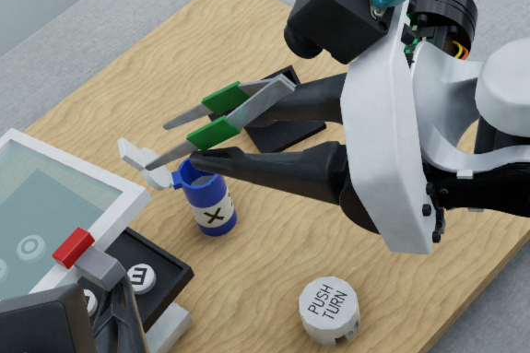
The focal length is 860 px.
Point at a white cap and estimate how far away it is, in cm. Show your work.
Position in the image: (331, 295)
Edge pixels: (325, 277), (333, 345)
Size in the image = √((333 - 325)² + (345 - 277)²) = 68 px
Actual size ≈ 3.7 cm
Distance from the camera = focal length × actual size / size in the image = 860 × 3.7 / 68 = 46.8 cm
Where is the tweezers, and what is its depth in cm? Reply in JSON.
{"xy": [273, 89], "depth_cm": 37.2}
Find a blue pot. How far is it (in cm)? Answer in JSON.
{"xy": [203, 199], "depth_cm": 51.2}
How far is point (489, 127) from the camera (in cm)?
34.4
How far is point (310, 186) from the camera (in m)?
0.368
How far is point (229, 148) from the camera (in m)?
0.396
